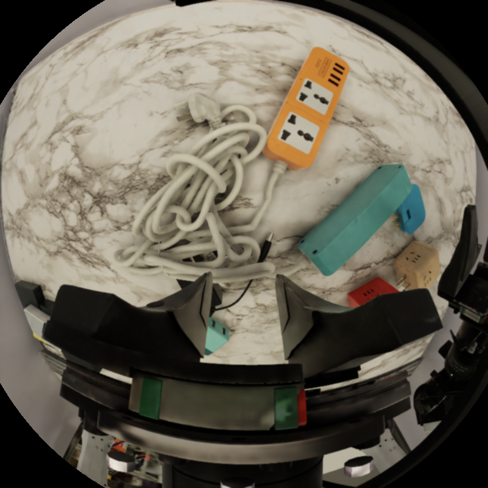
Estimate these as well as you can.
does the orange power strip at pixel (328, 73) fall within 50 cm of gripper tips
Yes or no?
Yes
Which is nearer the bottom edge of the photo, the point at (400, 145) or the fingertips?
The fingertips
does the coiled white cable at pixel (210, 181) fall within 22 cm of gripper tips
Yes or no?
Yes
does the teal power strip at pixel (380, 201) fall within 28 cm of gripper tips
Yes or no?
Yes
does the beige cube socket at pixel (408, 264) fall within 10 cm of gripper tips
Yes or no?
No
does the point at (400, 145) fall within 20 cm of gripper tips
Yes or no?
No
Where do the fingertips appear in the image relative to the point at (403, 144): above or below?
Below
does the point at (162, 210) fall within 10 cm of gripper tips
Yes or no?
Yes
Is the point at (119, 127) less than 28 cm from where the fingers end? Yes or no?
Yes
